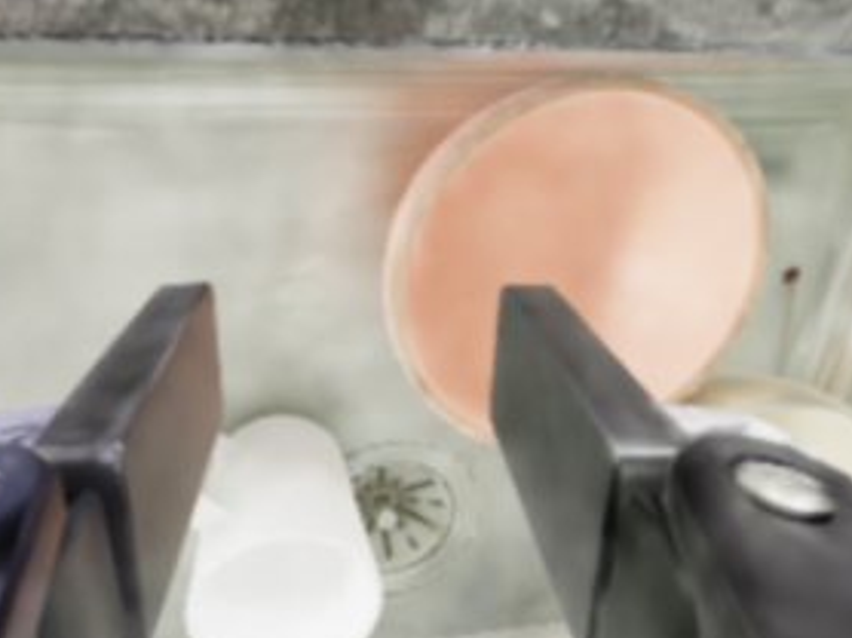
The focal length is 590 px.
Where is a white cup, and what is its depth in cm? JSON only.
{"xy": [308, 605], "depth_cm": 27.8}
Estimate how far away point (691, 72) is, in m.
0.27
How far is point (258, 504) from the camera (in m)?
0.24
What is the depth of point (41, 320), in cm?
27.8
